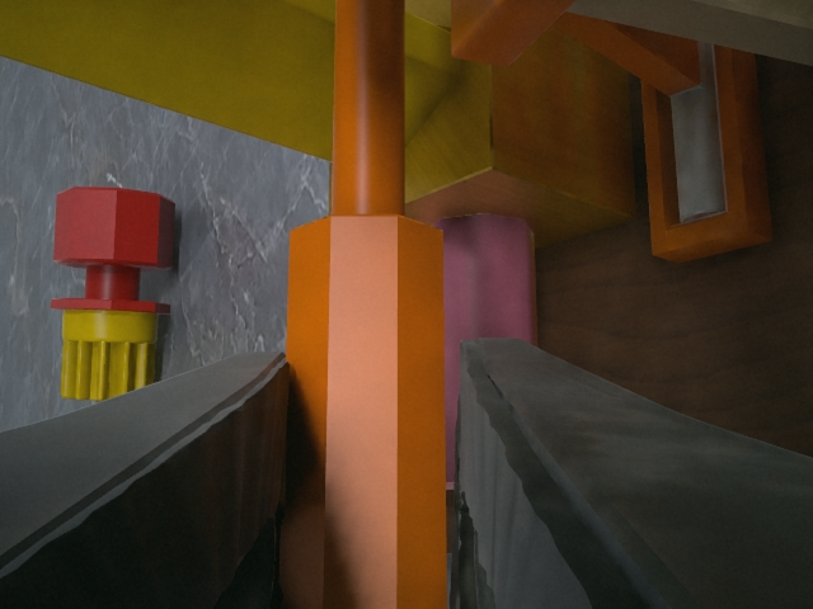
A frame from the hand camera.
Is the gripper to the left of the red octagonal knob at [88, 221] in the image? Write 1 for yes and 0 for no.

0

Tell me how much farther the gripper must advance to line up with the red octagonal knob at [88, 221]. Answer in cm.

Approx. 18.2 centimeters.

